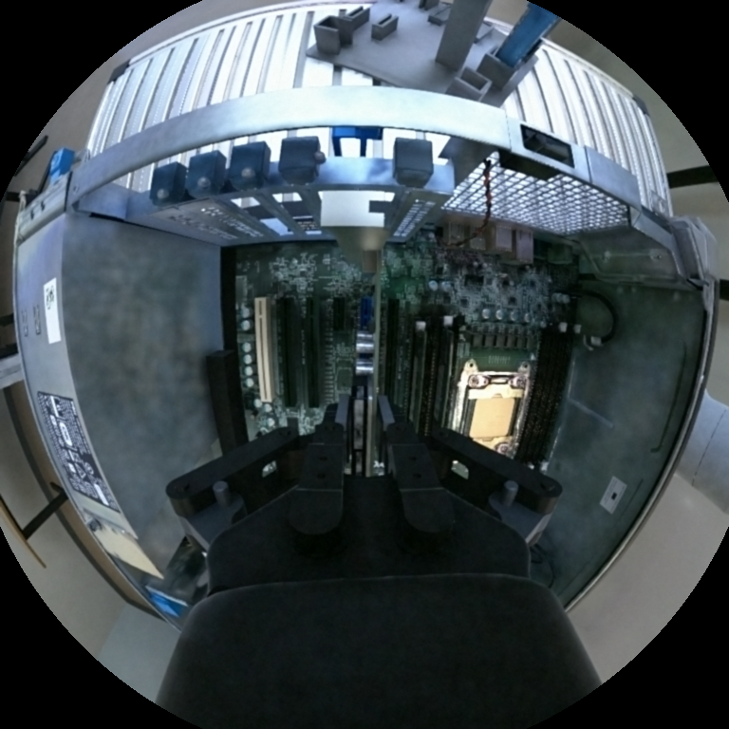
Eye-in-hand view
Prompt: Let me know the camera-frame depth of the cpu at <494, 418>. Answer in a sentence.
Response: The z-distance from the camera to the cpu at <494, 418> is 232 millimeters.

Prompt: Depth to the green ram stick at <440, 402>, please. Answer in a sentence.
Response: Measured from the camera, the green ram stick at <440, 402> is 210 millimeters away.

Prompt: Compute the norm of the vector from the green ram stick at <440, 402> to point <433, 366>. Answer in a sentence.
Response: distance from the green ram stick at <440, 402> to point <433, 366> is roughly 32 millimeters

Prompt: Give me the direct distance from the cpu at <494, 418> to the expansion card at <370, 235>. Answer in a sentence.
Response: The real-world distance between the cpu at <494, 418> and the expansion card at <370, 235> is approximately 209 millimeters.

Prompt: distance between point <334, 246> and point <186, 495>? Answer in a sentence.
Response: Going straight from point <334, 246> to point <186, 495> covers 190 millimeters.

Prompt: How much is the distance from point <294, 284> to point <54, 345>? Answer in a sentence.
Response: Going straight from point <294, 284> to point <54, 345> covers 171 millimeters.

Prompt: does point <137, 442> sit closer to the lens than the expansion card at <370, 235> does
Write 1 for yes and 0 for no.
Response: 0

